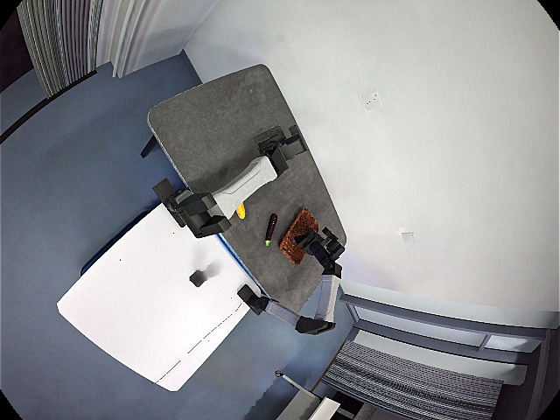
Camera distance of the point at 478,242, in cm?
96.2

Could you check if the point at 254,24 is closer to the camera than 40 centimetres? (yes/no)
No

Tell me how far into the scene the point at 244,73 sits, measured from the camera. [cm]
103.9

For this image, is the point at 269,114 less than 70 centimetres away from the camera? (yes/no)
No

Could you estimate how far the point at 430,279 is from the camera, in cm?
138.4

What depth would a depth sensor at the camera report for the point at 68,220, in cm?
101.9

